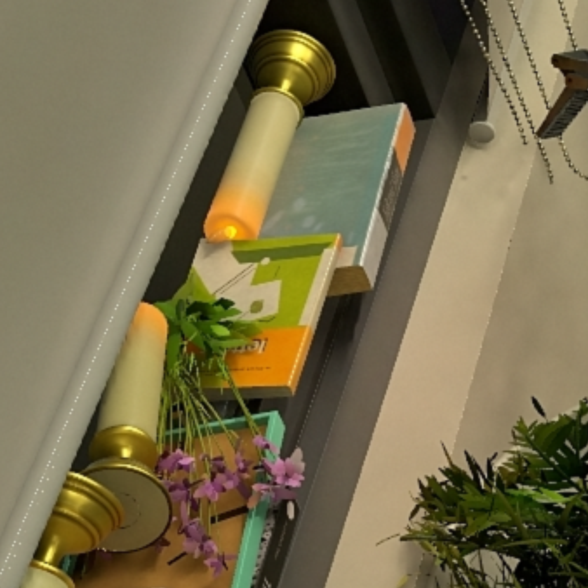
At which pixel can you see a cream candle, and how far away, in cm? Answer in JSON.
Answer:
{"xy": [235, 213], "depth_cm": 187.9}

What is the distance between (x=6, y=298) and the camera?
1215 mm

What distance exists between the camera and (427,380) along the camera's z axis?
193.2cm

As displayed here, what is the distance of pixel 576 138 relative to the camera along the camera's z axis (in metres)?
2.252

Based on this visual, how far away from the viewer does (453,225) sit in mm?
2086

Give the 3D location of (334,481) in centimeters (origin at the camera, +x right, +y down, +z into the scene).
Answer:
(3.0, 13.6, 182.3)

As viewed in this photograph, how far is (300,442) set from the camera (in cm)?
182.8

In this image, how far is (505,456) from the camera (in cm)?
186.3

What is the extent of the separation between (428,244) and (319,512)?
35.1 centimetres

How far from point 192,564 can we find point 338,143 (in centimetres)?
46.9

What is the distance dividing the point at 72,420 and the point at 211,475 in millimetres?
436

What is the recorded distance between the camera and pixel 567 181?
7.258 feet

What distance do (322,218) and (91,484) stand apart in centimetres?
42.5

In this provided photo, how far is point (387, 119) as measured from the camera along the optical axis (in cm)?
198.0

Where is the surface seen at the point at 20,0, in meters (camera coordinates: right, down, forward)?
(-0.136, -0.145, 1.267)
